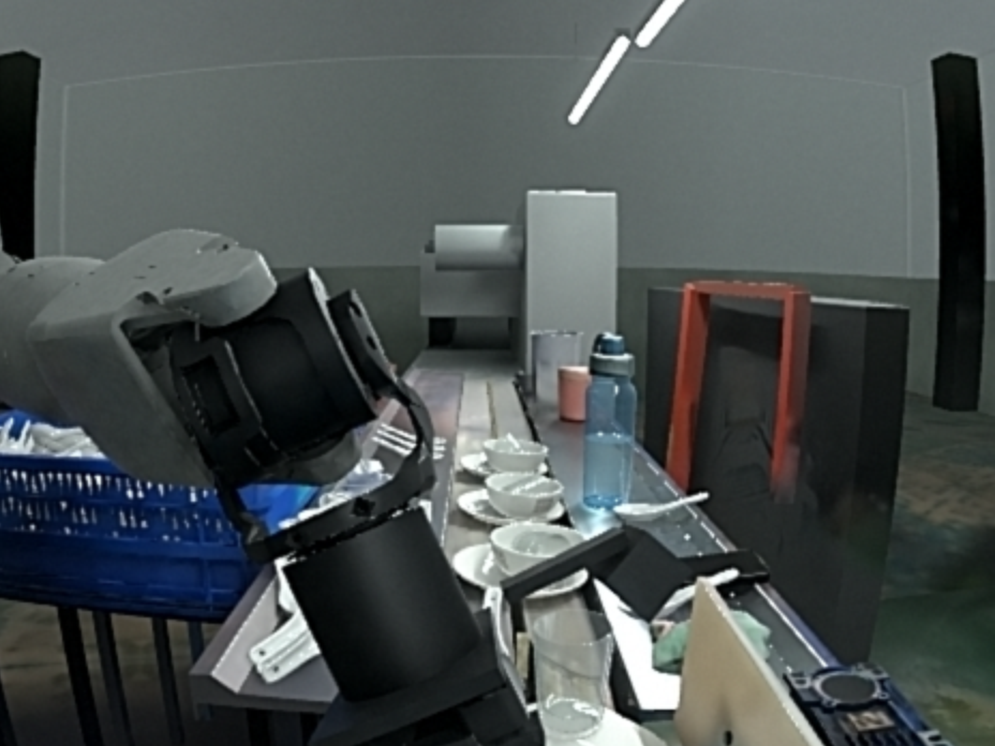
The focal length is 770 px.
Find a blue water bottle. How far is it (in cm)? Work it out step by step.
Position in the image: (614, 401)
Edge pixels: (606, 510), (612, 377)
Size in the image = √((612 − 606)² + (510 − 377)²) = 133 px
Physical size ≈ 19.0 cm
Depth = focal length × physical size / size in the image = 770 × 19.0 / 133 = 110.0 cm
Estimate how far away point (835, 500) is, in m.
1.75
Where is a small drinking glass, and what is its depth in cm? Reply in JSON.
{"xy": [584, 676], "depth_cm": 40.4}
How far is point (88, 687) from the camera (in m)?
1.31
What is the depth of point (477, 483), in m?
1.32
